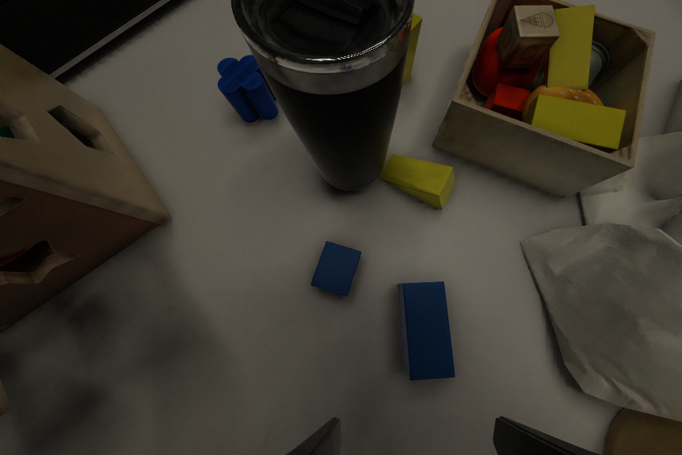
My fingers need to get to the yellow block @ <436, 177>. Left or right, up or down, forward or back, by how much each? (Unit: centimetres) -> Right 3.3 cm / up 7.6 cm / forward 13.9 cm
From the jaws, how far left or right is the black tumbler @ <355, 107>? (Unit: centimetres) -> Left 2.4 cm
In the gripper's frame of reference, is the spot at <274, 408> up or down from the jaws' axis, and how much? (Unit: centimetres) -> Down 8.1 cm
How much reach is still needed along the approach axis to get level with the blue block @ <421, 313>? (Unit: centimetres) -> About 8.1 cm
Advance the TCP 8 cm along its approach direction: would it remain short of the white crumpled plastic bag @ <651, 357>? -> No
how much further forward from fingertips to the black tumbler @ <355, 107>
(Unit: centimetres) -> About 4.9 cm
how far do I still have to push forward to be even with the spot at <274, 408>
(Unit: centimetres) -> About 7.3 cm
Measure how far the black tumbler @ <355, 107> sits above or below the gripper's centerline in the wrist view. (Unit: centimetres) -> Up 11.6 cm
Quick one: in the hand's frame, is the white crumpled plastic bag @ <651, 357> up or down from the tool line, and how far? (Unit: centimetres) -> Down 2.4 cm
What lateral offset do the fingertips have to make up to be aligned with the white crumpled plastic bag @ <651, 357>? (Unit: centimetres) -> Right 15.1 cm
